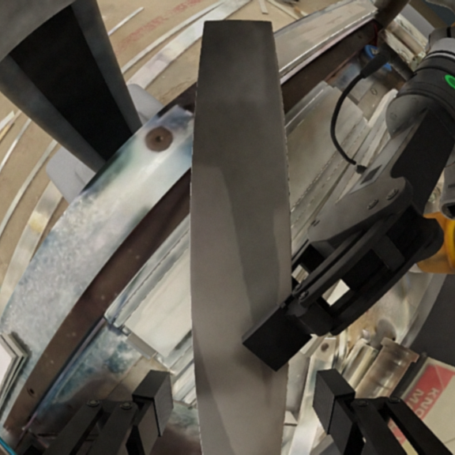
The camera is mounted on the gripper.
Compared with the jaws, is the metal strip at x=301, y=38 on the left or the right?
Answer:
Should be right.
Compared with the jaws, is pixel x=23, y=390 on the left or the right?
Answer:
Should be left.
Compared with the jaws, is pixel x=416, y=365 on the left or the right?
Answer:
Should be right.
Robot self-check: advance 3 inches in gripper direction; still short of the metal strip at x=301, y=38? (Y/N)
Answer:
Y
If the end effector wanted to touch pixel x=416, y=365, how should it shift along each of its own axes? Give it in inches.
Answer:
Measured from the fingertips in the end effector's frame, pixel x=416, y=365 lies 10.1 inches to the right, 4.7 inches down and 7.1 inches forward.
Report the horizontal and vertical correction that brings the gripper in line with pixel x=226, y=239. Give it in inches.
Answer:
Move the gripper 0.3 inches to the left and 2.4 inches up.
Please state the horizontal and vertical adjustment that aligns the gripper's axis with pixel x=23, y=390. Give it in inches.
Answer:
The in-plane displacement from the gripper axis to pixel x=23, y=390 amounts to 10.7 inches to the left and 5.2 inches down.
